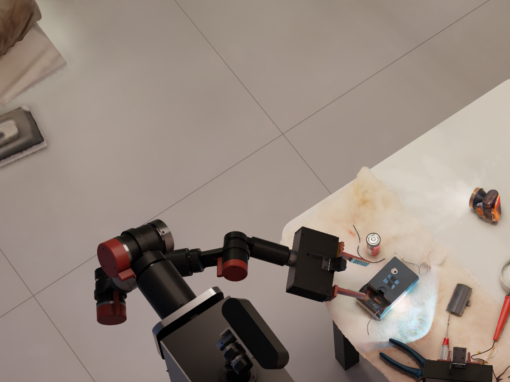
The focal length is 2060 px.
Does the headlamp measure wider than 0.17 metres across? no
Please determine how far apart the red battery at <371, 244> and the blue handled pliers at <412, 371> are. [metres] Number only. 0.30
Let me know the depth of the blue handled pliers at <412, 371>. [metres] Number only. 4.40
If you stretched a string from the dark grey rectangular box at <390, 288> straight to the headlamp at <489, 202>, how long would it be (metres)? Number only. 0.29
How far from the camera would you say the red battery at <371, 244> is (metres)? Number only. 4.49
